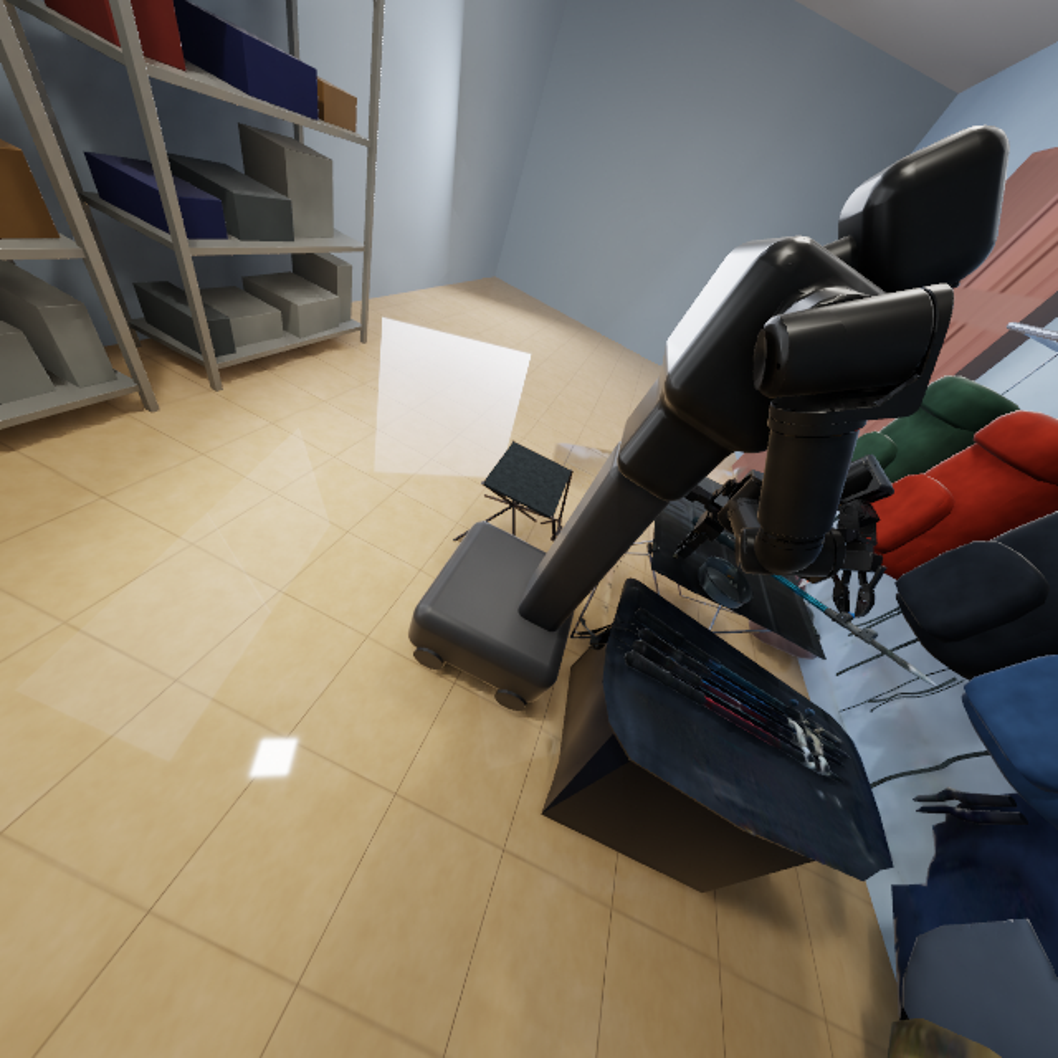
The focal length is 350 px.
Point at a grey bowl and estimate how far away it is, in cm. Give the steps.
Location: (713, 577)
Endpoints: (701, 565), (749, 603)
Span in pixels = sqrt((749 - 701)^2 + (603 - 565)^2) = 61 px
True span ≈ 16.6 cm
Distance = focal length * true span / span in pixels = 350 * 16.6 / 61 = 95.2 cm
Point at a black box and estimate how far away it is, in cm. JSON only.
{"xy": [663, 807], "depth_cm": 80.1}
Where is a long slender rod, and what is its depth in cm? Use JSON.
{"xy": [650, 655], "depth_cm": 85.2}
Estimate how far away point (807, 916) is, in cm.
103.4
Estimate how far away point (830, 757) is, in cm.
85.9
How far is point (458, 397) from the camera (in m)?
2.289
